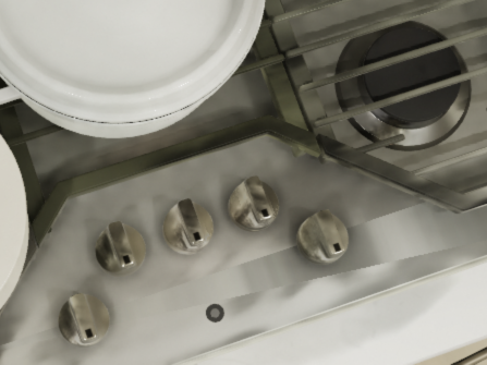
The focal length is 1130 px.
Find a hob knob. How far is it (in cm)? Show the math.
Pixel: (182, 223)
Endpoints: (169, 210), (205, 246)
Span in pixels = sqrt((205 - 169)^2 + (246 - 210)^2) = 51 px
Actual span ≈ 4.4 cm
Depth = focal length * actual span / span in pixels = 1130 * 4.4 / 51 = 97.5 cm
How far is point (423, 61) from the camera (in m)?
1.044
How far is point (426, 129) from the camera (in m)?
1.053
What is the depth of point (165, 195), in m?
1.018
